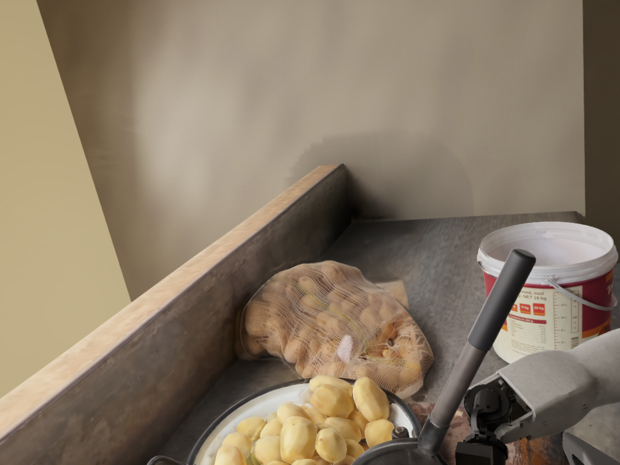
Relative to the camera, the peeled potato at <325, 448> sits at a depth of 95 centimetres.
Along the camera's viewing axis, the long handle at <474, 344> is 53 centimetres out.
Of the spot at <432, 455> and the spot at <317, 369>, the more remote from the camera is the spot at <317, 369>.
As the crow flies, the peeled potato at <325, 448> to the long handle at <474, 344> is 52 centimetres.
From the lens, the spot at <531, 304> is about 121 centimetres away.
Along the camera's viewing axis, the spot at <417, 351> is 136 centimetres out.
